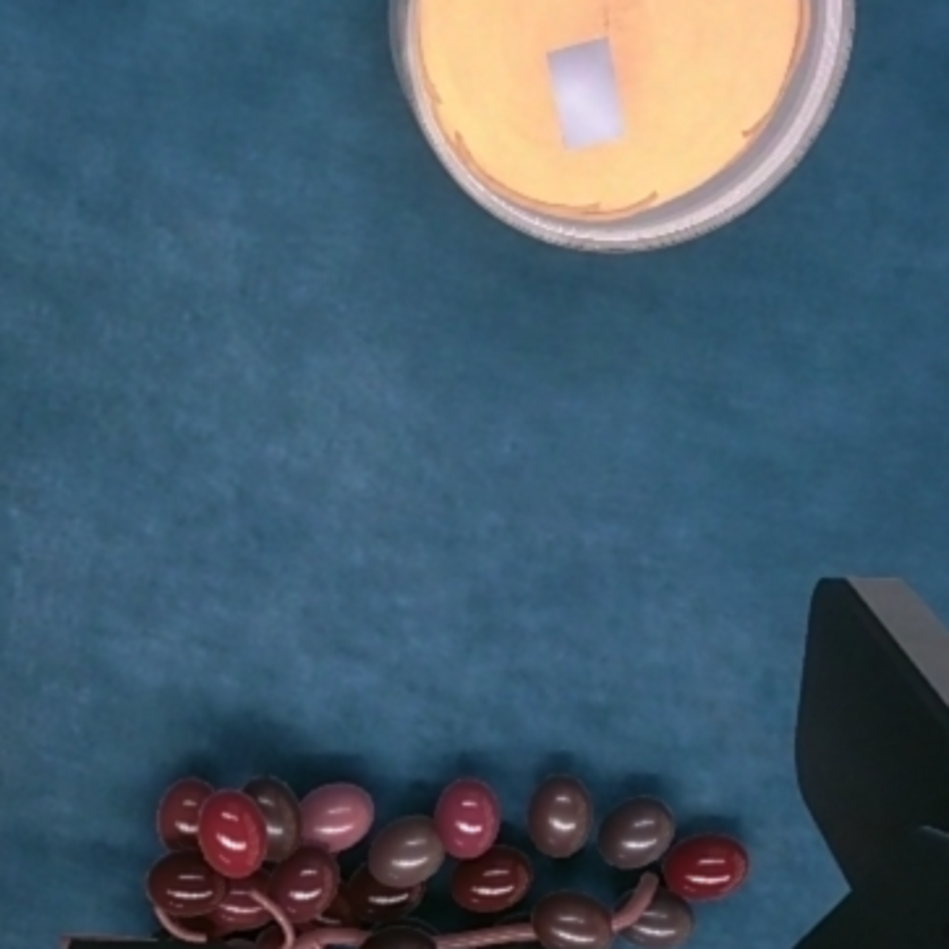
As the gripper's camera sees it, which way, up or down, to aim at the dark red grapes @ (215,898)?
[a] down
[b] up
a
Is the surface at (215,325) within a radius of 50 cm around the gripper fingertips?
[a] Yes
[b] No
a
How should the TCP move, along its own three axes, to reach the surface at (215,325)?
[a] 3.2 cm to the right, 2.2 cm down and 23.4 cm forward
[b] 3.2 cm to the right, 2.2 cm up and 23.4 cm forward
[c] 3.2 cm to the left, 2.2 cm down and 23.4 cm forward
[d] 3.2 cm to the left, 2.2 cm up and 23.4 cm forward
c
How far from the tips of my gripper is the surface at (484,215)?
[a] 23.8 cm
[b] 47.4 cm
a
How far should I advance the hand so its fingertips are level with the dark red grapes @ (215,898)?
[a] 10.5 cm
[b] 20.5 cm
b
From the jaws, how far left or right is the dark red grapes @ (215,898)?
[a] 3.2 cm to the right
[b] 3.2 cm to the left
b
